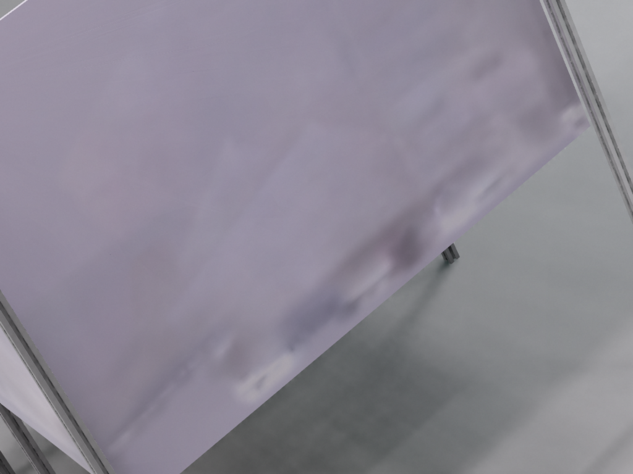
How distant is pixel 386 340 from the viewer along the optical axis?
553.6cm

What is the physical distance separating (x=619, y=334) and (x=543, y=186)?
0.639m

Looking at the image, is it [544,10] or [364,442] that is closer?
[364,442]

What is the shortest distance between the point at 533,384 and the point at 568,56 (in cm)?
94.7

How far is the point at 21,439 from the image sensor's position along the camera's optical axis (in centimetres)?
507.9

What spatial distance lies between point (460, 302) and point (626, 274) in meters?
0.415

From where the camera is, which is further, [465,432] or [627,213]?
[627,213]

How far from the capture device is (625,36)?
6.114 meters

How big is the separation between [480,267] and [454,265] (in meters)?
0.074

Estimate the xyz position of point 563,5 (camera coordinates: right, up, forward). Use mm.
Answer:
(481, 451, 4494)

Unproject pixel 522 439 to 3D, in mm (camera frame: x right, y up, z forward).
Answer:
(454, -448, 5097)

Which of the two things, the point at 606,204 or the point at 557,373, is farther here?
the point at 606,204

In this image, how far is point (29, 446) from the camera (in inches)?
201.11

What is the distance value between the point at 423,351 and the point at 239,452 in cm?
49.4

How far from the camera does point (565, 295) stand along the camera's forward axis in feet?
17.741

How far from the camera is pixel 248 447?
17.816ft

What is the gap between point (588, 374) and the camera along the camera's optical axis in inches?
203.71

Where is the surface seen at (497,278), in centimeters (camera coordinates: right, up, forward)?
(43.7, -10.0, 555.2)

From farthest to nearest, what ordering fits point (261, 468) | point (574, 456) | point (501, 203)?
point (501, 203), point (261, 468), point (574, 456)

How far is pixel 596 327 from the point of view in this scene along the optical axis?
17.331 ft

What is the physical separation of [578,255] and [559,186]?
287 mm

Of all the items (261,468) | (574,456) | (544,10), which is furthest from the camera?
(544,10)

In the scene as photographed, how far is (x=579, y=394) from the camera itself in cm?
513.5
